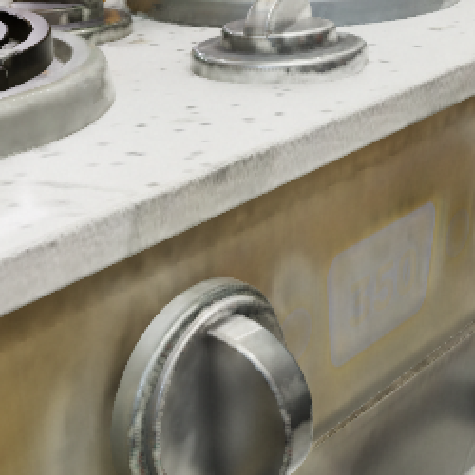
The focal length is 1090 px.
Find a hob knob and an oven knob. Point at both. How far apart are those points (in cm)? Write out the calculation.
Hob knob: at (265, 23), depth ≈ 30.9 cm
Oven knob: at (206, 441), depth ≈ 24.9 cm
Gap in the image plane ≈ 11.3 cm
Depth gap = 30.9 − 24.9 = 6.0 cm
Straight-line distance = √(gap in the image plane² + depth gap²) = √(11.3² + 6.0²) = 12.8 cm
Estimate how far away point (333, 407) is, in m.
0.321
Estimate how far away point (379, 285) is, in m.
0.323
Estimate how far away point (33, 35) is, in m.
0.288
